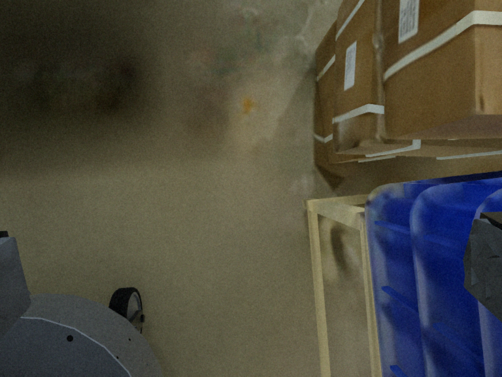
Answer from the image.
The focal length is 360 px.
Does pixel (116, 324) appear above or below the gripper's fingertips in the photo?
below
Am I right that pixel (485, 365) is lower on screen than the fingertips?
yes
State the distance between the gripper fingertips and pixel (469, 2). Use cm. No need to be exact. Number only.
44
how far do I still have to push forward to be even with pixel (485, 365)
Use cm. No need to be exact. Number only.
15
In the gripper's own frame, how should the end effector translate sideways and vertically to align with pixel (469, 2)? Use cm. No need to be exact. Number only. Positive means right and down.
(24, -11)
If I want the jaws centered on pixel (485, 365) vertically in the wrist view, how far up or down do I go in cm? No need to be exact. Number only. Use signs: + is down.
17
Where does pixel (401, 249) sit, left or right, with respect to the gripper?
right
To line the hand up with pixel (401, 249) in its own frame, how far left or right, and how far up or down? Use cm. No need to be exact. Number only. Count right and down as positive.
(20, 17)
